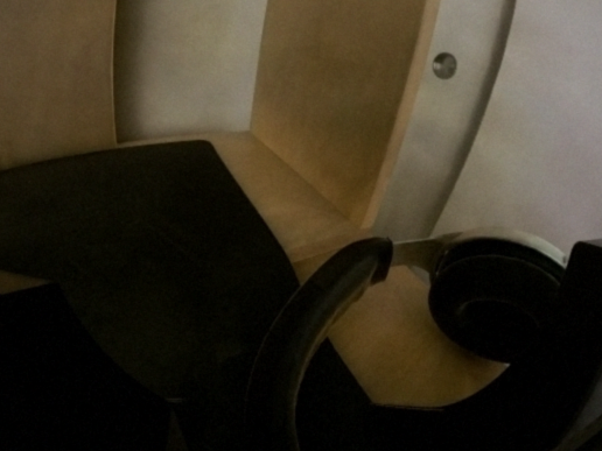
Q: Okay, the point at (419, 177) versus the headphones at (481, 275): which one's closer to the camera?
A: the headphones at (481, 275)
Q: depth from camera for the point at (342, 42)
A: 210 millimeters
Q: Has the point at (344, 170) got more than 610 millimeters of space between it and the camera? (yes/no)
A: no
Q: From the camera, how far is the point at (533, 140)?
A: 347 millimeters
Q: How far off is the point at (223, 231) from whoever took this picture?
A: 204 millimeters
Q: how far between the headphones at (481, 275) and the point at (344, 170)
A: 154 millimeters
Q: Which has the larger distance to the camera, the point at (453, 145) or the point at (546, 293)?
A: the point at (453, 145)
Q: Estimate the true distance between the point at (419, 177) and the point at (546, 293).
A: 572 millimeters
